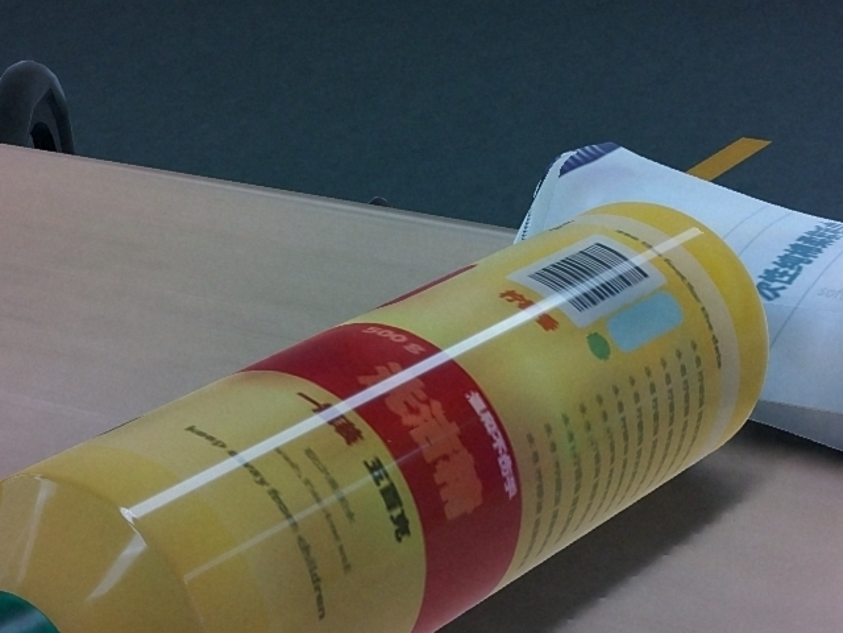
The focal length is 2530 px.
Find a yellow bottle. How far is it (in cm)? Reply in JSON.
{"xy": [152, 512], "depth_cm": 40.1}
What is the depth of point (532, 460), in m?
0.469
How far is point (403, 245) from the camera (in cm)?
72.0
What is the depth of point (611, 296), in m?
0.506
